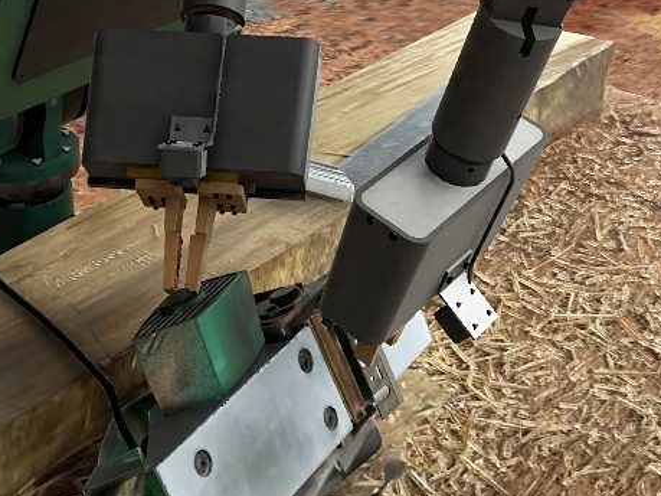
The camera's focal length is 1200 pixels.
The surface at (115,84): less than 40 centimeters from camera? (Y/N)
N

camera to the surface at (357,310) distance pls
In centimeters, please. Number only.
67.6

Say whether the surface at (300,46) is located less than 200 centimeters from the camera that shot this. (Y/N)
Y

Tell me the distance from the viewpoint to the surface at (231,405). In centimeters, please. Number only.
70.3

Give the depth of the surface at (583,279) relative to the camera. In centimeters, please. Number only.
108.9

Please tell me the depth of the surface at (261,428) as seen from the camera. In centimeters, please. Number only.
72.1

